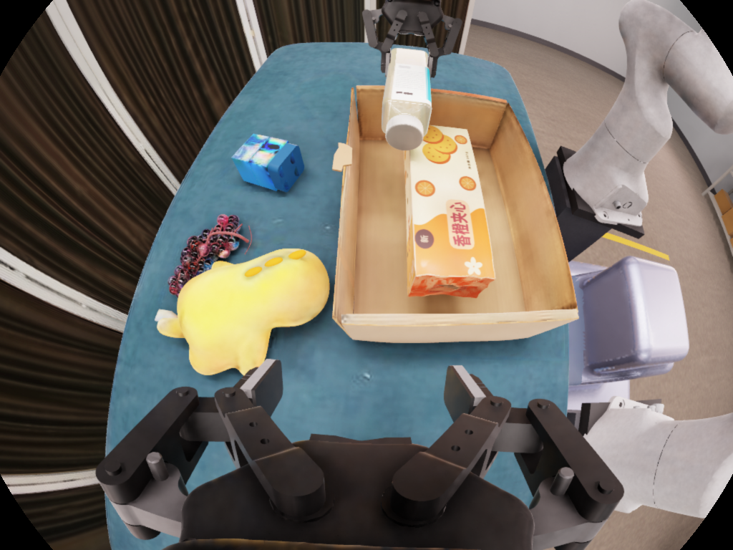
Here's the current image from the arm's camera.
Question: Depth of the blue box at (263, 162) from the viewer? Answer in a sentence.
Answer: The blue box at (263, 162) is at a depth of 390 mm.

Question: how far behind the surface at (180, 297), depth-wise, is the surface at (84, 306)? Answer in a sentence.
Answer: Depth-wise, the surface at (84, 306) exceeds the surface at (180, 297) by 172 mm.

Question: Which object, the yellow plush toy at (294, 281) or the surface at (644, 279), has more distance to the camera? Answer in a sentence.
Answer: When the yellow plush toy at (294, 281) and the surface at (644, 279) are compared by camera distance, the farther is the surface at (644, 279).

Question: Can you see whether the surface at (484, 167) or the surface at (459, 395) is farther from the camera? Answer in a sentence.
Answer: Of the surface at (484, 167) and the surface at (459, 395), the one sitting further away is the surface at (484, 167).

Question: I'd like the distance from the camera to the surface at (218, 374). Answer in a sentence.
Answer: The distance between the lens and the surface at (218, 374) is 336 mm.

